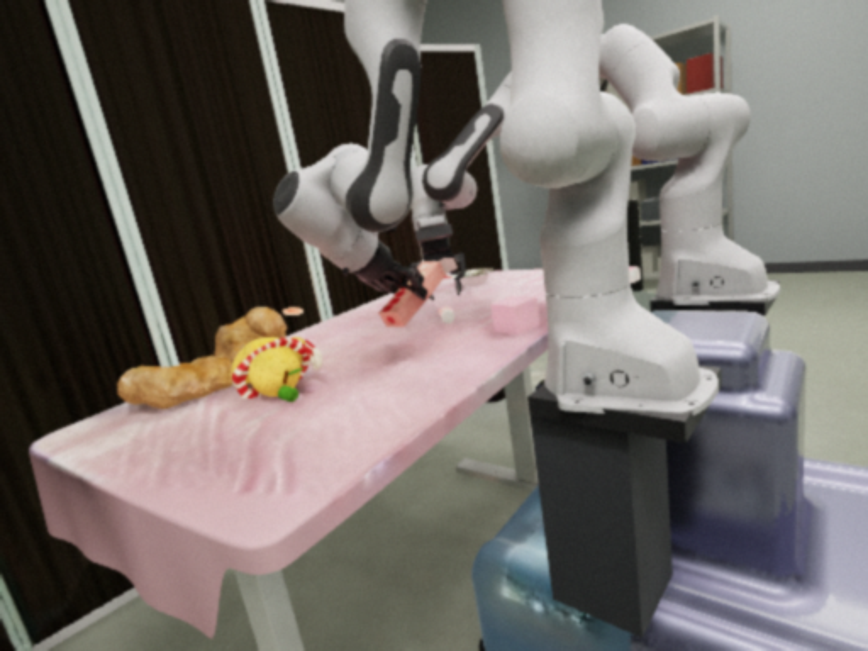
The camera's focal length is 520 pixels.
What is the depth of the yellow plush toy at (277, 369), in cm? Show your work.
Actual size ≈ 13.5 cm
Endpoints: (232, 369), (306, 369)
Apparent size = 306 − 232 = 74 px
Depth = focal length × actual size ÷ apparent size = 520 × 13.5 ÷ 74 = 94.9 cm
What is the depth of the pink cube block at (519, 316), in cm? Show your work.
Actual size ≈ 10.0 cm
Endpoints: (491, 316), (538, 316)
Apparent size = 538 − 491 = 47 px
Depth = focal length × actual size ÷ apparent size = 520 × 10.0 ÷ 47 = 110.6 cm
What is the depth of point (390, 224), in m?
0.767
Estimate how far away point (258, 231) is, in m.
1.744
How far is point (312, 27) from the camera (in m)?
1.825
